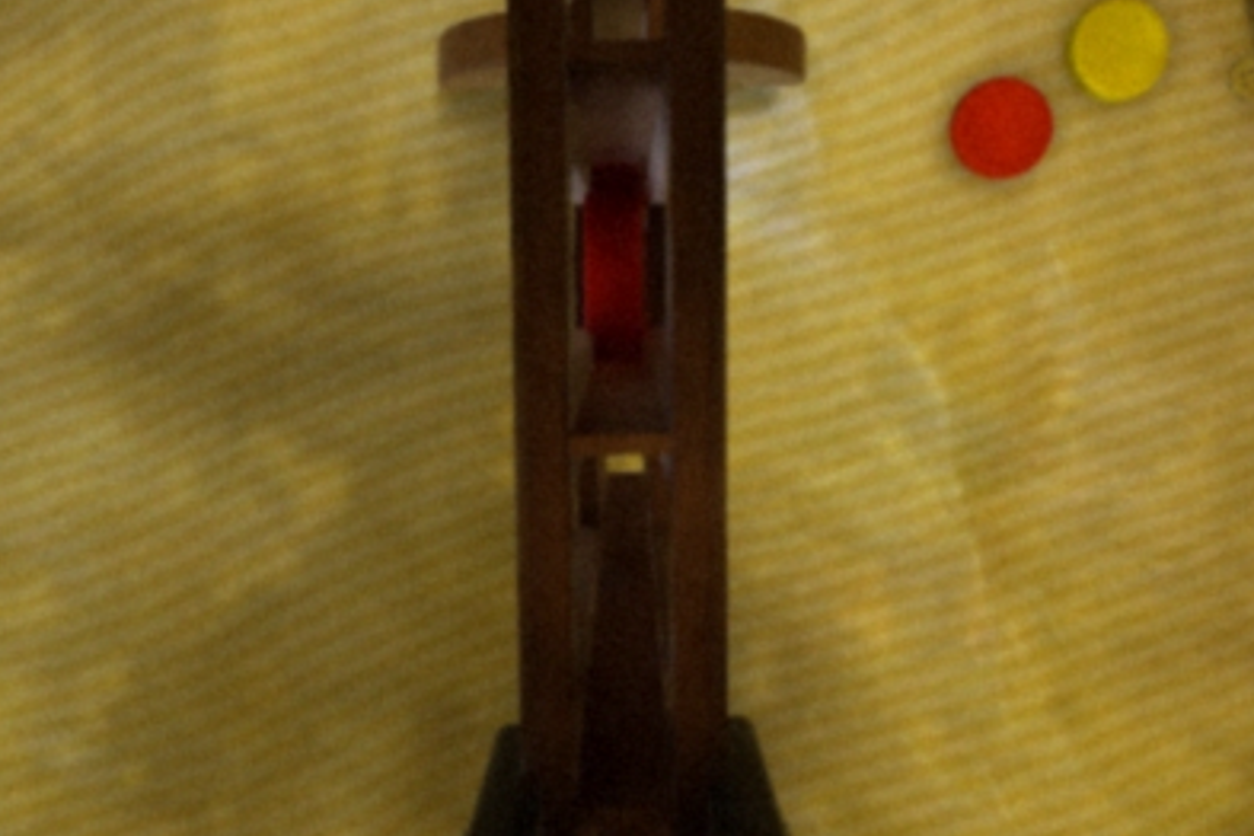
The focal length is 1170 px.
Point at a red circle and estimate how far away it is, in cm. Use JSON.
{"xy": [1006, 129], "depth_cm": 37.3}
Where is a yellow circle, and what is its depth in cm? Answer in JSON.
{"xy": [1112, 59], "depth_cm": 37.2}
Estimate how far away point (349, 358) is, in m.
0.392
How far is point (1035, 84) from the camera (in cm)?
37.8
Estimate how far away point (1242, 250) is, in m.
0.385
